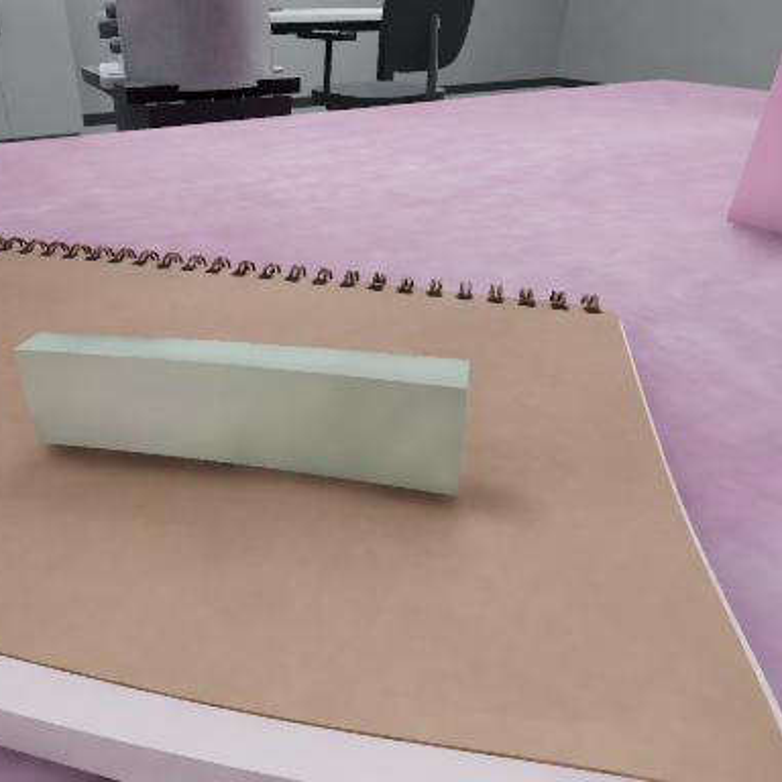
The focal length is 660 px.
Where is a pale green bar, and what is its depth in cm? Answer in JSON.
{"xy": [62, 377], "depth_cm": 11.4}
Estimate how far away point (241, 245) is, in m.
0.255
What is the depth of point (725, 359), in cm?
17.6
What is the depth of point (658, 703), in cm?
7.2
